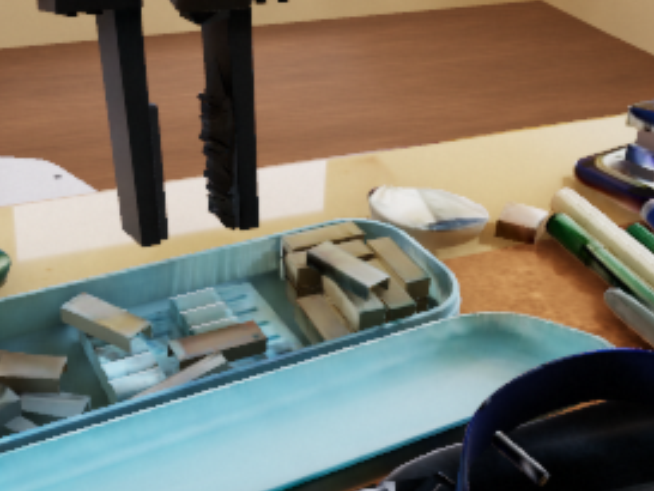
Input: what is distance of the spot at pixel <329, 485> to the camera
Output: The camera is 26.1 centimeters from the spot at pixel <329, 485>.
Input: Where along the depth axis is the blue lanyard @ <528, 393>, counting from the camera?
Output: It's about 26.3 centimeters away.
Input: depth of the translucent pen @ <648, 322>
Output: Close to 39.8 centimeters.
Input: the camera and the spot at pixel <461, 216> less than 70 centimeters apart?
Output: yes
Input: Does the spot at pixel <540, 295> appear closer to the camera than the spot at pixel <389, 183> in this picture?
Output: yes
